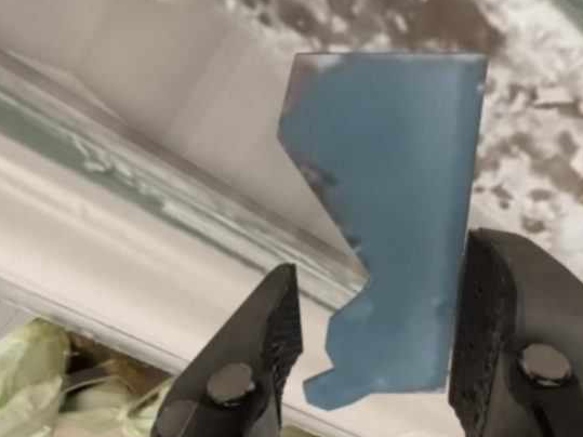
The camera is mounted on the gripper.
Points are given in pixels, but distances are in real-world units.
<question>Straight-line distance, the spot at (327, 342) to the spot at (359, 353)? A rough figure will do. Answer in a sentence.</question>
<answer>The distance from the spot at (327, 342) to the spot at (359, 353) is 1 cm.</answer>
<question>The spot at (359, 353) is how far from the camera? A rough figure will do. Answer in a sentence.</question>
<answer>The spot at (359, 353) sits 14 cm from the camera.</answer>
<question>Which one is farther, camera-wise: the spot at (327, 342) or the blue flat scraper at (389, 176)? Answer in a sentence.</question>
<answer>Of the spot at (327, 342) and the blue flat scraper at (389, 176), the more remote from the camera is the spot at (327, 342).</answer>
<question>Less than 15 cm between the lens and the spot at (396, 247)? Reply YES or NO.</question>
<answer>YES</answer>
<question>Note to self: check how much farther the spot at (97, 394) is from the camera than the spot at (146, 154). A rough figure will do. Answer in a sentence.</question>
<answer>Along the depth axis, the spot at (97, 394) lies beyond the spot at (146, 154) by 137 cm.</answer>
